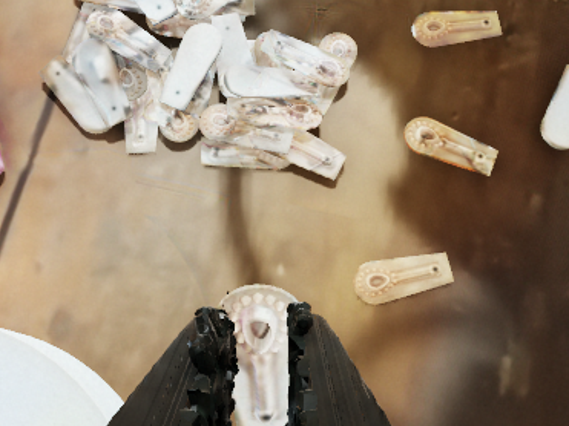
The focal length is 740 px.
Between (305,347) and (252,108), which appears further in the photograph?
(252,108)

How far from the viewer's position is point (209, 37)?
21.8 cm

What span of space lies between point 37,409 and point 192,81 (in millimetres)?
102

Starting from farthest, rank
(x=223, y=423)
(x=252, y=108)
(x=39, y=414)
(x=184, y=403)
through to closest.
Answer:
(x=252, y=108) → (x=39, y=414) → (x=223, y=423) → (x=184, y=403)

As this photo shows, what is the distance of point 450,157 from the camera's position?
0.22 metres

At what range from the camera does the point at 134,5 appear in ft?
0.73

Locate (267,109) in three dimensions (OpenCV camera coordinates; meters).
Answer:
(-0.005, -0.030, 0.213)

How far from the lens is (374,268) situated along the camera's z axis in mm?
209

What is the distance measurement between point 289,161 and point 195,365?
13.9 cm

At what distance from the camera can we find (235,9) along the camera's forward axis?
0.738 feet

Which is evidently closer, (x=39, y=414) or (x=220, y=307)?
(x=220, y=307)

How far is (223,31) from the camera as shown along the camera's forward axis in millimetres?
221

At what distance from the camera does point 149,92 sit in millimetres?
220

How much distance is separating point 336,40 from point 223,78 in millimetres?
38

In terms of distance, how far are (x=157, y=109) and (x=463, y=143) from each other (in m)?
0.09

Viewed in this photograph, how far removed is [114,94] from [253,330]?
0.13 metres

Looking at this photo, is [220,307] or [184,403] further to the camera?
[220,307]

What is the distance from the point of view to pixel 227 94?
8.57 inches

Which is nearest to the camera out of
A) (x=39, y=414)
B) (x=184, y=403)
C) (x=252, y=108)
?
(x=184, y=403)

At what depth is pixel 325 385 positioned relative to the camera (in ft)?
0.25

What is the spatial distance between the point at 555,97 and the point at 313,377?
175mm

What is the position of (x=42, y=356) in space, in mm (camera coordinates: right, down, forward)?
(-52, 30, 160)

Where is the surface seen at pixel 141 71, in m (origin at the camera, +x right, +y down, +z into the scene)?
(-0.043, -0.043, 0.220)
